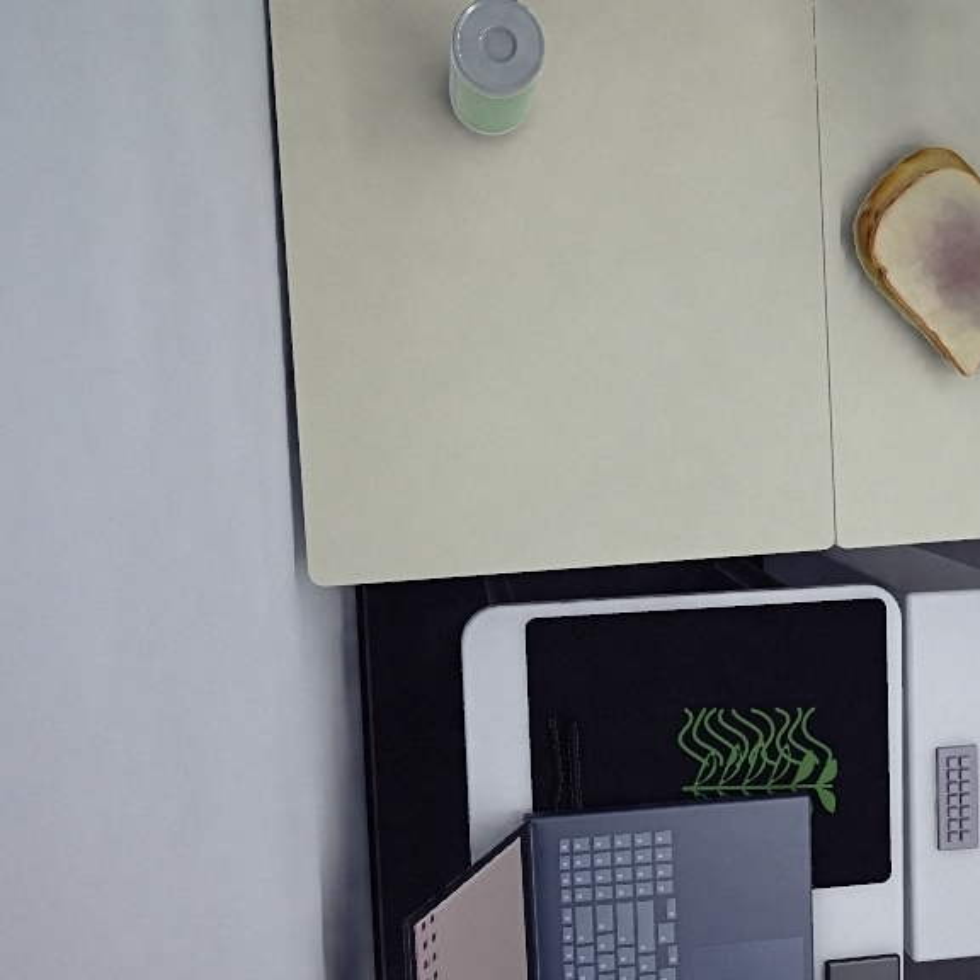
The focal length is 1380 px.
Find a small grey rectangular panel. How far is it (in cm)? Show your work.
Location: (962, 812)
Edges: (957, 745), (957, 850)
Span in the image = 850 - 745 = 105 px
Actual span ≈ 10.1 cm
Depth = focal length * actual span / span in the image = 1380 * 10.1 / 105 = 132.7 cm
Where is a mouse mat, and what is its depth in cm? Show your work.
Location: (797, 679)
Edges: (530, 756), (889, 741)
Span in the image = sqrt((889 - 530)^2 + (756 - 741)^2) = 359 px
Actual span ≈ 33.5 cm
Depth = focal length * actual span / span in the image = 1380 * 33.5 / 359 = 128.8 cm
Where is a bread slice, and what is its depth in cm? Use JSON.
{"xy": [975, 273], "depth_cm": 105.5}
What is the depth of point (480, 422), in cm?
104.6
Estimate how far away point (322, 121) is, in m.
1.01
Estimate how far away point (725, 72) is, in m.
1.05
